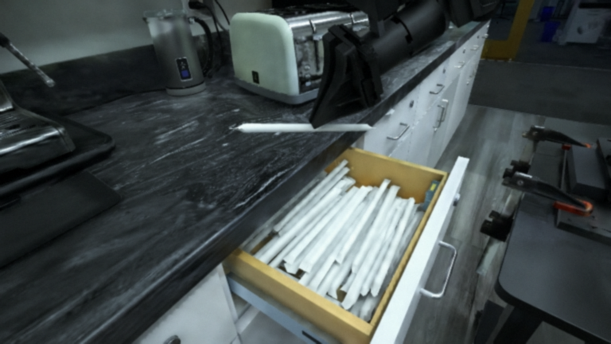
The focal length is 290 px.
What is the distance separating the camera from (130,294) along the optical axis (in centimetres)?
26.4

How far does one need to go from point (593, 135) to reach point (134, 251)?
2.900ft

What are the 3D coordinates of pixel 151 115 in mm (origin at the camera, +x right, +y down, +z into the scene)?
(-334, -122, 630)

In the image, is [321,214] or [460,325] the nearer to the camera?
[321,214]

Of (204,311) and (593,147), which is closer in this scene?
(204,311)

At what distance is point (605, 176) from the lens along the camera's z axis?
452mm

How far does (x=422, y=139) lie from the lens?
1.209 meters

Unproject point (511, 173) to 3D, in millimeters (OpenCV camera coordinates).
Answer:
(456, 3, 641)

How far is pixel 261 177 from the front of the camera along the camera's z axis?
0.415 m

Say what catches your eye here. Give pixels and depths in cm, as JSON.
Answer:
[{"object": "drip tray", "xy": [35, 140], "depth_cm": 39.5}, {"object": "silver container", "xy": [179, 56], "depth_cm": 68.6}, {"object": "black flat tray", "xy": [56, 218], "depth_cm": 35.1}, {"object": "wrapped straw", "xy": [325, 128], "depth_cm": 43.4}]

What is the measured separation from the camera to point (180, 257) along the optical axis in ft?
0.977

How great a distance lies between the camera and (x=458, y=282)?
4.043 ft

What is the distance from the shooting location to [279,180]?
1.332 feet

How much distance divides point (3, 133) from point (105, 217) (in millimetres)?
211

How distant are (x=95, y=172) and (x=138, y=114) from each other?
0.240m

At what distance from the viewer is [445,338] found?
104.6cm

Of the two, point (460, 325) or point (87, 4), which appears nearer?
point (87, 4)

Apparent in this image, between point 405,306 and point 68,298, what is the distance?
32.0cm
